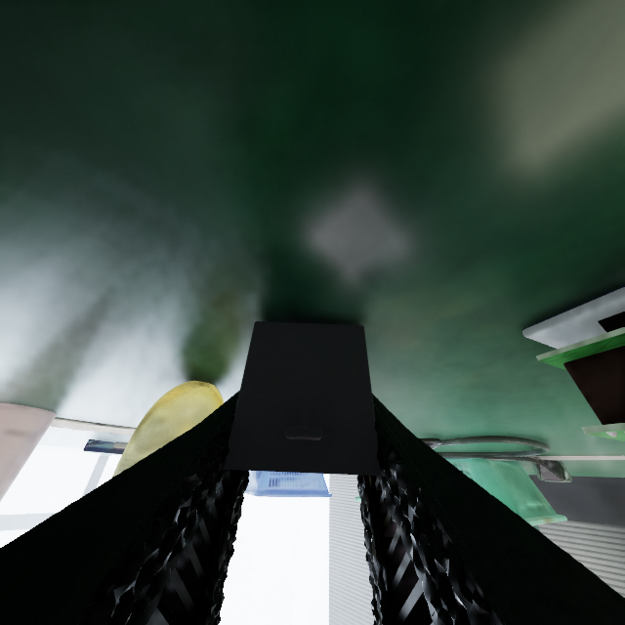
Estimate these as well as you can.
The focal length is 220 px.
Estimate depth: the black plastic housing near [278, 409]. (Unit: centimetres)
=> 6.4
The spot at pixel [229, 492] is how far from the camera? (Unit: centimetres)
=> 6.6
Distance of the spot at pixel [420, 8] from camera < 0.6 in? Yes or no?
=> No
